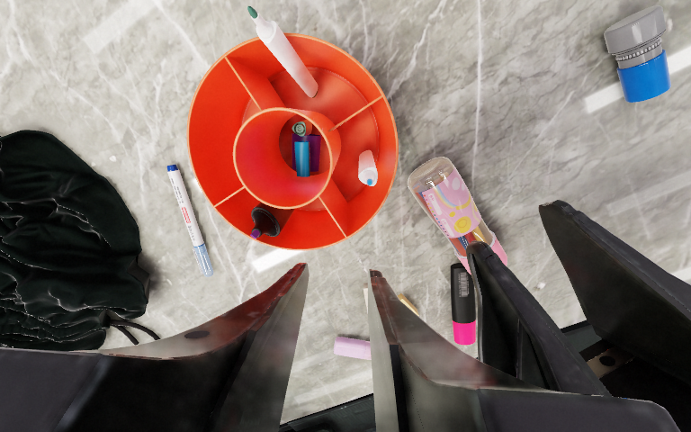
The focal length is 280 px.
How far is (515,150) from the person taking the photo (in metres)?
0.28

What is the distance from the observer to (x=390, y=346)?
71mm

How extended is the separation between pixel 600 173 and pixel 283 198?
0.31m

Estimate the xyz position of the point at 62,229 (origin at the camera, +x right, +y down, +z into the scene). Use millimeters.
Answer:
(-310, 15, 308)

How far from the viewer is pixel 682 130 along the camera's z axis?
0.874 ft

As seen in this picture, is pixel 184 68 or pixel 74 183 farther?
pixel 74 183

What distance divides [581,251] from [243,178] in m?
0.18

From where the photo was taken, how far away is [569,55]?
0.25m

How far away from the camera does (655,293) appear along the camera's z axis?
98 mm

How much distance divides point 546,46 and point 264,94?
0.25 metres

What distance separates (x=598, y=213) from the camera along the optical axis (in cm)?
29.8

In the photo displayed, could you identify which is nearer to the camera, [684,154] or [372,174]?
[372,174]

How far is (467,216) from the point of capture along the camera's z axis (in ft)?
0.86

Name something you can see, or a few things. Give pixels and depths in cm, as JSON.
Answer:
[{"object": "blue grey bottle", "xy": [643, 33], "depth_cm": 21.5}]

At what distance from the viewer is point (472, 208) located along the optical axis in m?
0.26

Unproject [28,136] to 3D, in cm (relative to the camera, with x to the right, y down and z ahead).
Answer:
(-32.2, -8.1, 28.6)

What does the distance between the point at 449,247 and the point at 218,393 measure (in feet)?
0.98

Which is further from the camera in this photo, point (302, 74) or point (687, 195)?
point (687, 195)
